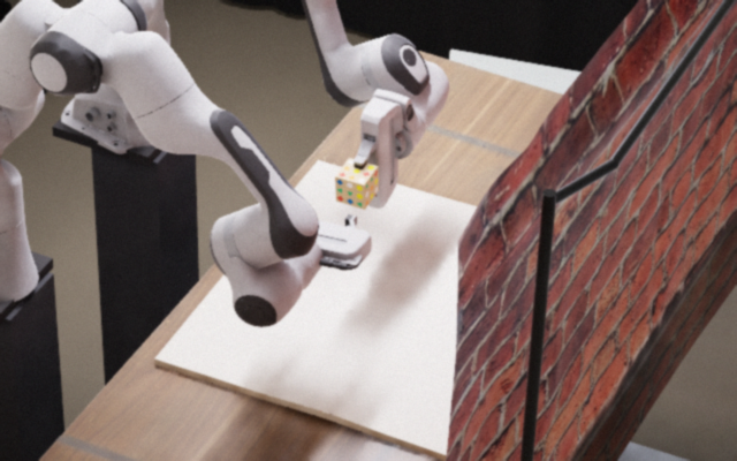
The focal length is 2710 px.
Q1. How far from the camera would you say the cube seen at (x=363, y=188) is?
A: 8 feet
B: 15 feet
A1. B

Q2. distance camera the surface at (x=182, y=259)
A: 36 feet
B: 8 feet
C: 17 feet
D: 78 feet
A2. C

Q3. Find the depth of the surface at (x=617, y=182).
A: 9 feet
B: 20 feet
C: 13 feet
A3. C

